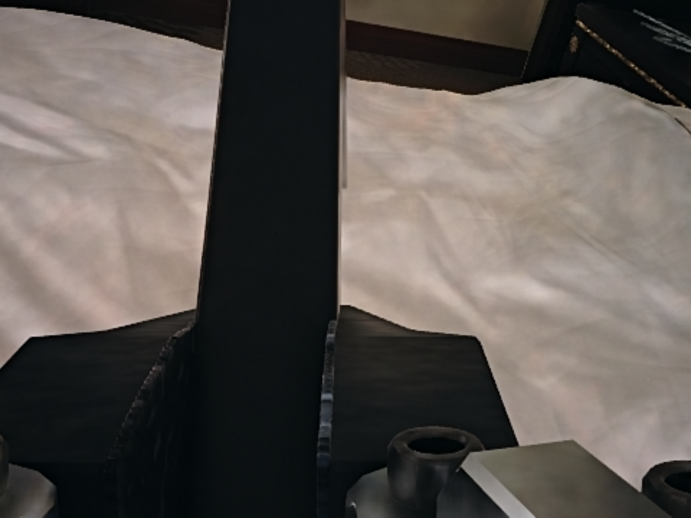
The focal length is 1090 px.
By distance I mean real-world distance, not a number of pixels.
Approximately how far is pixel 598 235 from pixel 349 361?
4.191ft

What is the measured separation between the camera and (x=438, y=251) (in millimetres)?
1186

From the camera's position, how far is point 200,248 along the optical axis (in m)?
1.067

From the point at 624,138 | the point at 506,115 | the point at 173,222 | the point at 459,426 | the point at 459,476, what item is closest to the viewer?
the point at 459,476

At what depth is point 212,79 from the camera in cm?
142.5

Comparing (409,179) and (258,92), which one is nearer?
(258,92)

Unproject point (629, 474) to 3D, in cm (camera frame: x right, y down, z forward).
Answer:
(23.3, 17.7, 89.5)

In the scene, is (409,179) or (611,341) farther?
(409,179)

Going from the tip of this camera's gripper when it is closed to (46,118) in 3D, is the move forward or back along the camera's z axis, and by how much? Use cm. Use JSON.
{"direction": "forward", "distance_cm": 107.9}

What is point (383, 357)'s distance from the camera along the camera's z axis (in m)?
0.086

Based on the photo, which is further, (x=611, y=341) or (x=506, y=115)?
(x=506, y=115)

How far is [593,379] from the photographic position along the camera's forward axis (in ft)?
3.324

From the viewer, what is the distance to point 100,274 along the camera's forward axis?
0.960 meters

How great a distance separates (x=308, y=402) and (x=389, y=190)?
3.898 feet

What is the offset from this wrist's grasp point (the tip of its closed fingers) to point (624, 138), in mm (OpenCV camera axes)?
(401, -178, 1413)

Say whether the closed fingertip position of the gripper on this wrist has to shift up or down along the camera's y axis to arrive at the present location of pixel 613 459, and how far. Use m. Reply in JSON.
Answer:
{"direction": "down", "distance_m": 0.159}

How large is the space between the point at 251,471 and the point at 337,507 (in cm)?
2.6

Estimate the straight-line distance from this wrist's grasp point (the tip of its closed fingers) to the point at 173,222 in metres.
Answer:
0.975

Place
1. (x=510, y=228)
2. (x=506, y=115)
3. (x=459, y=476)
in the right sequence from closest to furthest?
(x=459, y=476), (x=510, y=228), (x=506, y=115)

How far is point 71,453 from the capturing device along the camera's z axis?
0.068 metres

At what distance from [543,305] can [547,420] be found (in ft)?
0.718

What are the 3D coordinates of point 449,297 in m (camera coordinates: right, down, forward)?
(0.107, 0.039, 1.115)

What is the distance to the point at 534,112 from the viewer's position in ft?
5.624

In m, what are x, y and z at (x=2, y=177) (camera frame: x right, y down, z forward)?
(-0.341, -0.081, 1.087)

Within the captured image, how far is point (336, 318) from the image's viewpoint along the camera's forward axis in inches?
4.06

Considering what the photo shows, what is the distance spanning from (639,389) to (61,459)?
0.987 metres
